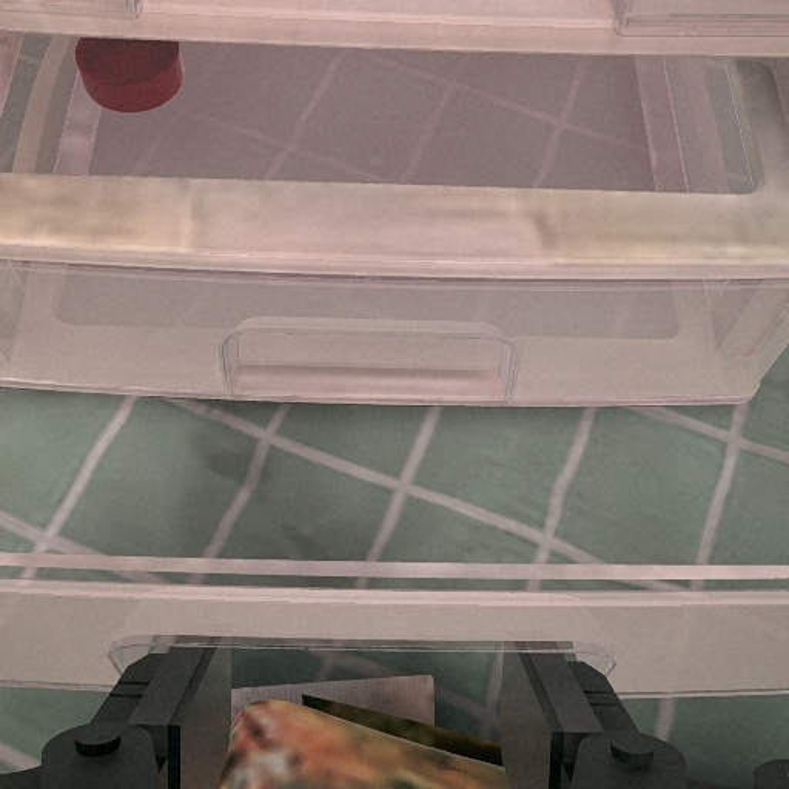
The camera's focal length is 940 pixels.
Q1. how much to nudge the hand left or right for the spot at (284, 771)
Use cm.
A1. Left: 1.5 cm.

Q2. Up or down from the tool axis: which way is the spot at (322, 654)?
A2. Down.

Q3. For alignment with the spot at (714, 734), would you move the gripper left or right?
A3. Right.

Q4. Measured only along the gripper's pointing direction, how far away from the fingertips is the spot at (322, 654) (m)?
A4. 0.078 m.

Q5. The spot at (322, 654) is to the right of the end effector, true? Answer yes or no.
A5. No.

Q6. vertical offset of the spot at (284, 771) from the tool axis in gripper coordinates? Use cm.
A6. Down: 2.0 cm.

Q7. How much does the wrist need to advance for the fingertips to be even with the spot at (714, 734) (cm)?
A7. 6.9 cm.

